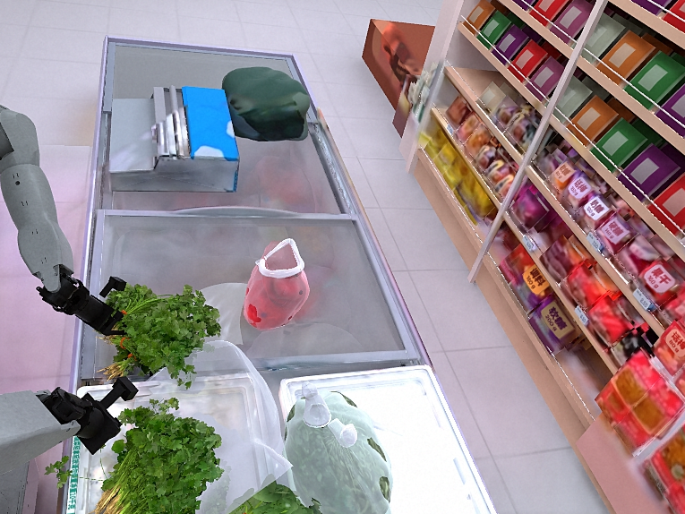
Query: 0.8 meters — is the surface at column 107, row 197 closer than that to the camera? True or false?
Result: False
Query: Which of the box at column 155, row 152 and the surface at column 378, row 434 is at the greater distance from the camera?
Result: box at column 155, row 152
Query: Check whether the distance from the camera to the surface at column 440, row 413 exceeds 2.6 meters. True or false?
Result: False
